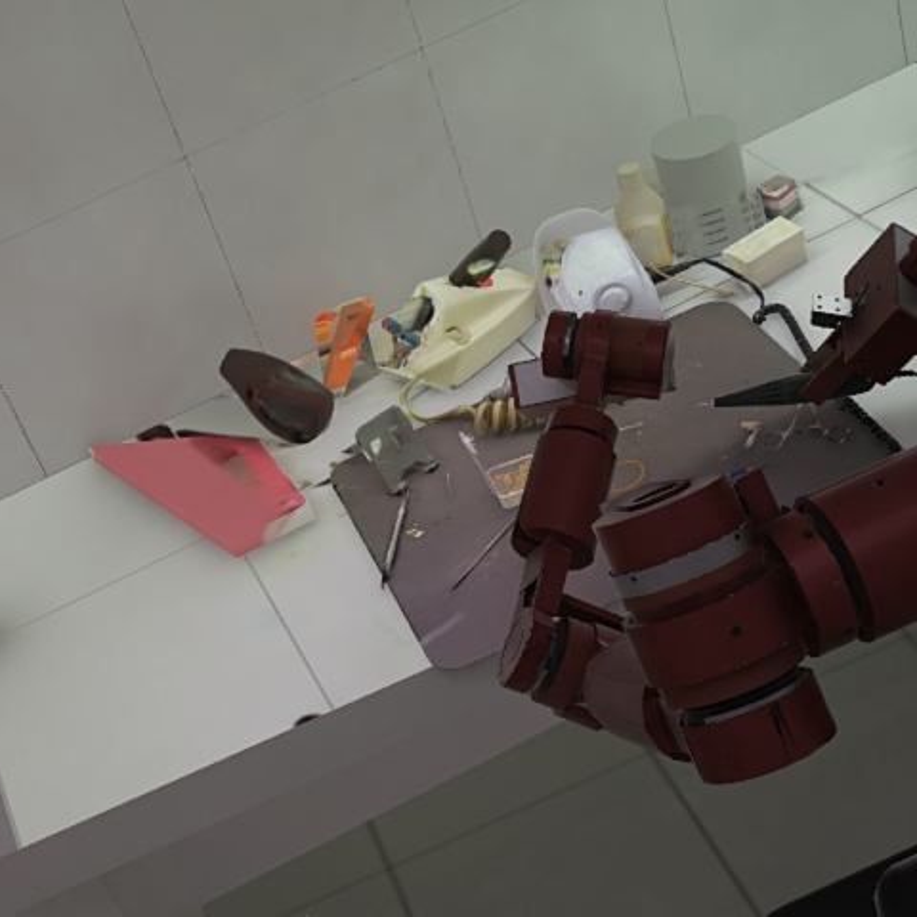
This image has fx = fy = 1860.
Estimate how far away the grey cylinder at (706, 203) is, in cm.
211.7
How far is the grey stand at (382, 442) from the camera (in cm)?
198.2
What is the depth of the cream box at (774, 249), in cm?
214.3
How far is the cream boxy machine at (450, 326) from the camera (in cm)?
219.9
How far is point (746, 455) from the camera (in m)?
1.84
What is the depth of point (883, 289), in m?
1.64
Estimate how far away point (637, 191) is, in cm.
207.6
